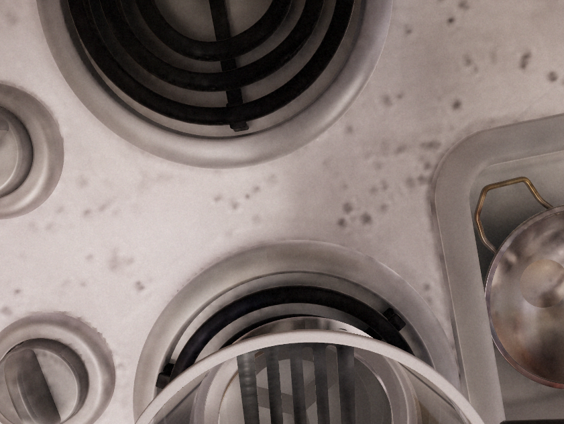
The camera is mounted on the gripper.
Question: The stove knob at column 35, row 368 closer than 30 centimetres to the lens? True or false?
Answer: true

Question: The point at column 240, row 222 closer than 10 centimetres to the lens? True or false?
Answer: false

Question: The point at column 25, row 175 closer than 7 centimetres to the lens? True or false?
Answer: false

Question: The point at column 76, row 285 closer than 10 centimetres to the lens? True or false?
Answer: false

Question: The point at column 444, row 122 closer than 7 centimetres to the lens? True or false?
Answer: false

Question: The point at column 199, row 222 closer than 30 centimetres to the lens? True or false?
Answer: true

